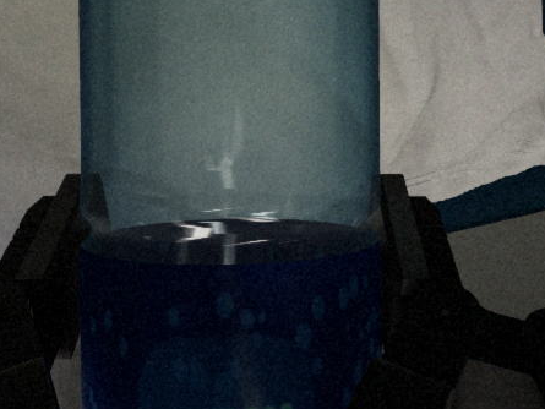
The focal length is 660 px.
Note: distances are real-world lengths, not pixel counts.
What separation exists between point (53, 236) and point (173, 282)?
3.2 centimetres

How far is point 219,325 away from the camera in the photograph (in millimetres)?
115

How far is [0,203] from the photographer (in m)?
0.41

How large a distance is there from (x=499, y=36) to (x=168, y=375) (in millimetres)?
233

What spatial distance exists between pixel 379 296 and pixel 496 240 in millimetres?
1860

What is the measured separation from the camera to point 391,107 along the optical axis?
0.32m

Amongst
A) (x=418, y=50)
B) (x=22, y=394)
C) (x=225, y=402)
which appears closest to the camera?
(x=22, y=394)

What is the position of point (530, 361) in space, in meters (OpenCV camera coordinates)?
(0.042, 0.025, 0.109)

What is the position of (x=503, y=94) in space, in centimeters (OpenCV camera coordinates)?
(11.4, -5.4, 31.9)

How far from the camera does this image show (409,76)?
0.30m

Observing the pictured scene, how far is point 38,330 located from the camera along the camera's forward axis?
123 mm

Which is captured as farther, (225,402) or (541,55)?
(541,55)

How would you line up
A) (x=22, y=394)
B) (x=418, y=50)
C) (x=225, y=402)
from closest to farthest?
(x=22, y=394) < (x=225, y=402) < (x=418, y=50)

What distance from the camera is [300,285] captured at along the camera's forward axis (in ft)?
0.39

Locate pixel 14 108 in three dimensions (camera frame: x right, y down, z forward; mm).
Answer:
(-127, -48, 326)

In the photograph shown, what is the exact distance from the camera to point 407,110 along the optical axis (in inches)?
12.71

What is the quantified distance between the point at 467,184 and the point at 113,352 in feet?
0.99

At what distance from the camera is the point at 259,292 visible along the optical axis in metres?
0.12

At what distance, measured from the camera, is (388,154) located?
0.35 m

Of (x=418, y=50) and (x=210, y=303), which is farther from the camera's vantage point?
(x=418, y=50)

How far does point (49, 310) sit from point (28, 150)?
10.34 inches

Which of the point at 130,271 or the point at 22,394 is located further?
the point at 130,271
